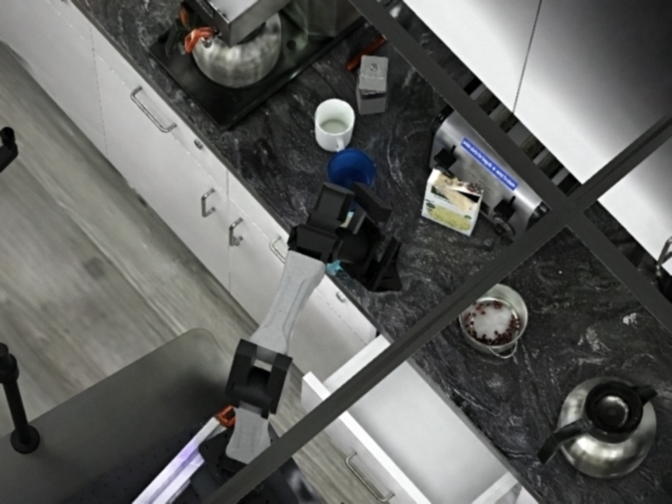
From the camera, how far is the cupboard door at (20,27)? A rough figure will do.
Approx. 5.2m

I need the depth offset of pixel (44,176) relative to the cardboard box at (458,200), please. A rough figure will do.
Approx. 1.1m

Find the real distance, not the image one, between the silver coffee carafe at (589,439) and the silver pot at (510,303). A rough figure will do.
Approx. 0.3m

